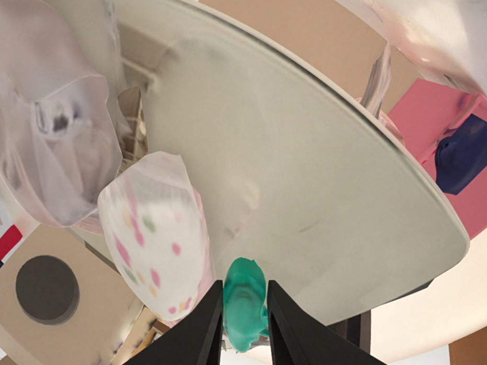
To get the tool pointing straight at the dark grey hand wheel, which way do I go and by how much? Give it in mm. Answer: To line the gripper up with the dark grey hand wheel, it should move 160 mm left and 38 mm down.
Estimate how much forward motion is left before the fingertips draw even with the dark grey hand wheel. Give it in mm. Answer: Moving straight along its axis, the tool tip reaches the level of the dark grey hand wheel after 10 mm.
